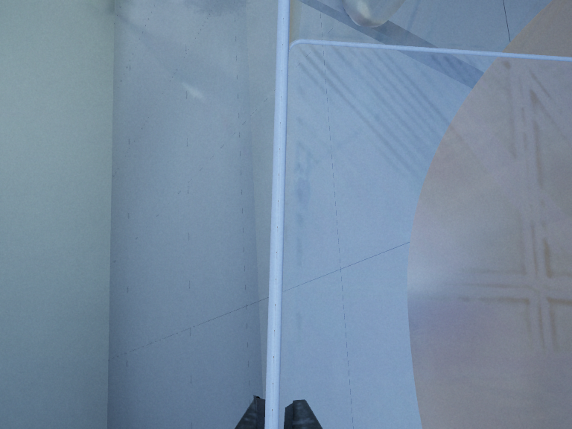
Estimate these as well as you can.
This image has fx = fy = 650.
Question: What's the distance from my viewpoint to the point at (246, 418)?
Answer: 12.5 centimeters

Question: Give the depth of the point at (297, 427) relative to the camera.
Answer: 11.9 centimeters

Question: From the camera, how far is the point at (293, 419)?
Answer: 12.4 centimeters

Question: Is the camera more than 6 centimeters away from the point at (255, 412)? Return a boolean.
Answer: true

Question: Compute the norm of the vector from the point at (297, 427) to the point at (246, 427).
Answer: 0.9 centimeters

